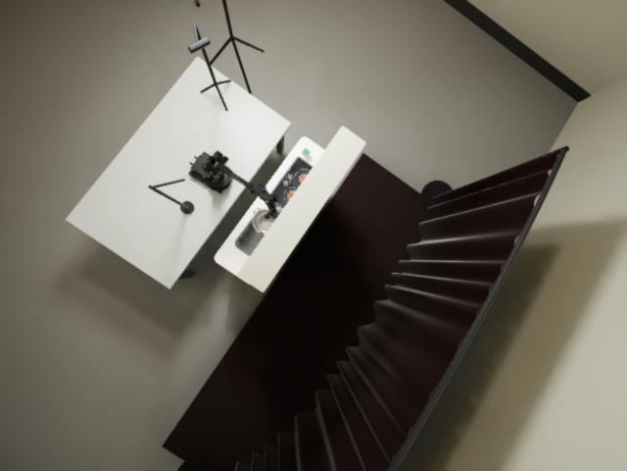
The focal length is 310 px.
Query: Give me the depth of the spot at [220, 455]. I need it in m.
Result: 2.00
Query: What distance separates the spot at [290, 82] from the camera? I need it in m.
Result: 2.24
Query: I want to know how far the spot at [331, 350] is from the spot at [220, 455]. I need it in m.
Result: 0.96
